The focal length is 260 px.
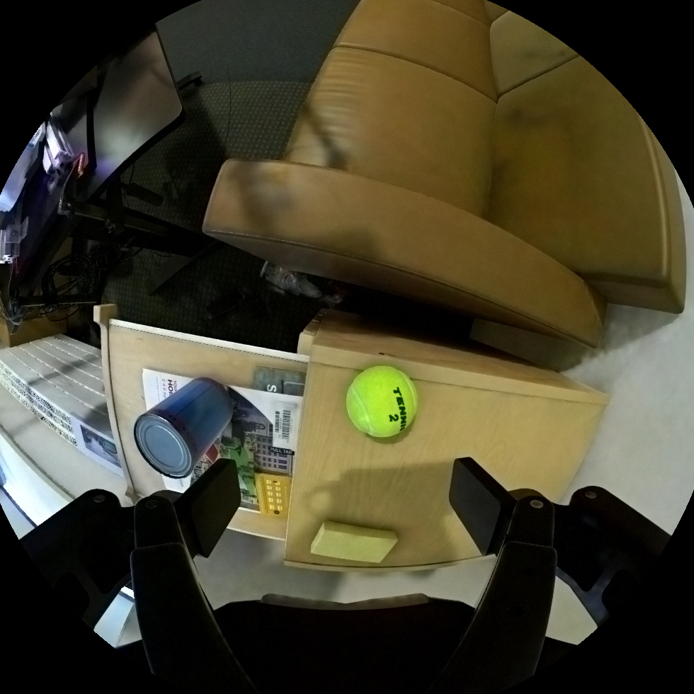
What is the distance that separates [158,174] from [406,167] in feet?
3.737

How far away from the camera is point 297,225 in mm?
264

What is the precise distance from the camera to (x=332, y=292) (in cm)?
94.8

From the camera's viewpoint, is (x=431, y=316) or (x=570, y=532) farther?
(x=431, y=316)

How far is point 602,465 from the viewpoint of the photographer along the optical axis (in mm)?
280

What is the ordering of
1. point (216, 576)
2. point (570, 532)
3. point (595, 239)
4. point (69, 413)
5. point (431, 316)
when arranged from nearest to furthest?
1. point (570, 532)
2. point (595, 239)
3. point (216, 576)
4. point (69, 413)
5. point (431, 316)

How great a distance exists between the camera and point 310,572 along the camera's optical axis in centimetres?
39.0

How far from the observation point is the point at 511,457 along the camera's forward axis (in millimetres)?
306

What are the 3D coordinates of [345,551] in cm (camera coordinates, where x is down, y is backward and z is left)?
(30.1, -30.1, 0.1)

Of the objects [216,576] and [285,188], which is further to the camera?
[216,576]

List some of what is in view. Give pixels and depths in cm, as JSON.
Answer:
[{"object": "tennis ball", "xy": [379, 387], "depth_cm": 21.0}, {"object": "blue tin", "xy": [179, 416], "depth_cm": 19.9}, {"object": "grey-green document", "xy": [283, 384], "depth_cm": 29.8}, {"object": "pale yellow block", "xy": [364, 544], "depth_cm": 29.8}]

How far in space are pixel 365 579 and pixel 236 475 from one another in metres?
0.544

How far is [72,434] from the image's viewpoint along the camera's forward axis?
0.396 meters

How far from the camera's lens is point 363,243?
0.273 meters

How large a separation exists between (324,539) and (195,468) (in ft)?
0.717

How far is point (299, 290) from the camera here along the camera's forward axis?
94.7cm

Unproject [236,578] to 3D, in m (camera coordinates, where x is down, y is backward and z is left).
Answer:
(0.445, -0.324, 0.212)

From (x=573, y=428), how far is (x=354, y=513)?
15.16 inches
